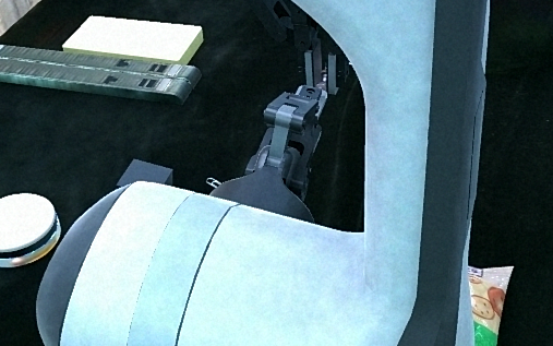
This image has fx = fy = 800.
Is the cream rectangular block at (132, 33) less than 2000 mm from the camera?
yes
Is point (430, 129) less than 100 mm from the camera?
no
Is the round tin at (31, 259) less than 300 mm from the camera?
no
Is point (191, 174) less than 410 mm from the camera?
no
